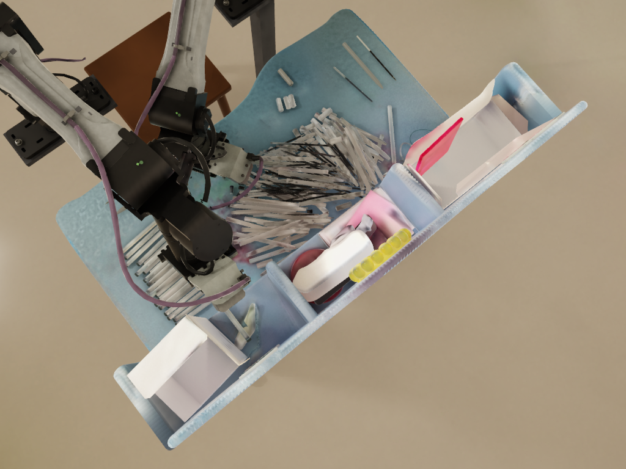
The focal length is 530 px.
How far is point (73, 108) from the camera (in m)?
0.607
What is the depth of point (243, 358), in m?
0.781
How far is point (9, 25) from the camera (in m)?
0.598
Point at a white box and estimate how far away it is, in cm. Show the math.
Position in the image: (197, 368)
Endpoints: (158, 397), (221, 332)
Size in the image = √((221 − 158)² + (397 − 332)²) = 91 px
True size ≈ 13.1 cm
Depth = focal length × true size / size in the image = 530 × 13.1 / 91 = 76.3 cm
